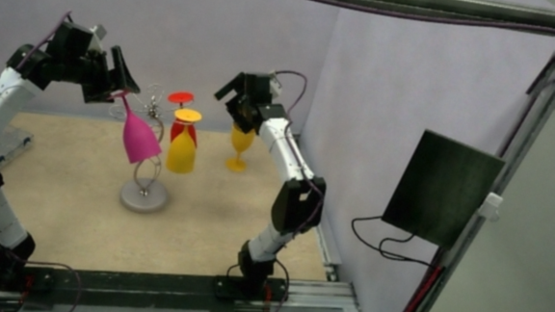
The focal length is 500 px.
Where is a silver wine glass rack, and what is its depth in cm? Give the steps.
Pixel: (145, 202)
Edge pixels: (120, 192), (160, 183)
Size in pixels = √((160 - 120)² + (192 - 183)²) = 41 px
Actual size ≈ 13.0 cm
Distance from the camera = focal length × actual size / size in pixels = 500 × 13.0 / 41 = 158.5 cm
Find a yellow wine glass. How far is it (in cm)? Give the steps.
Pixel: (181, 143)
Edge pixels: (178, 173), (184, 128)
Size in pixels = √((184 - 178)² + (173 - 128)²) = 45 px
Actual size ≈ 12.9 cm
Distance from the camera = focal length × actual size / size in pixels = 500 × 12.9 / 45 = 143.3 cm
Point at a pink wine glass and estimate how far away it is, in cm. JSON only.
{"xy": [140, 135], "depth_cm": 118.7}
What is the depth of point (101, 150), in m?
1.734
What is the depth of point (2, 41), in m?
1.717
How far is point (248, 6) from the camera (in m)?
1.725
